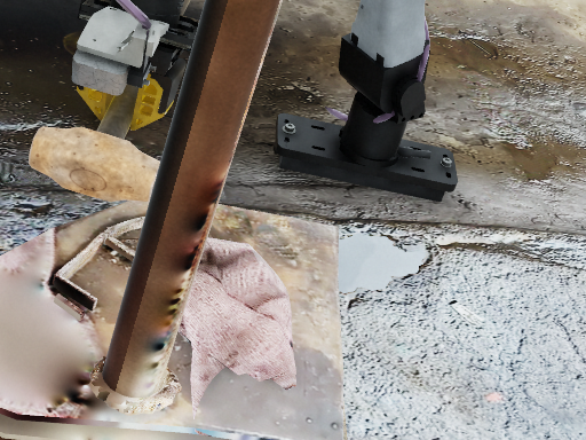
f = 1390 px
| the pink cloth rag at <232, 312> distance from lens | 1.097 meters |
| Euclidean distance the spot at <61, 338> to the pink cloth rag at <232, 312> | 0.137 meters |
| the spot at <71, 188> range from camera | 1.112 meters |
| distance from camera to the spot at <198, 309> | 1.087 meters |
| the spot at <255, 322> to the spot at <237, 260> dist | 0.058 meters |
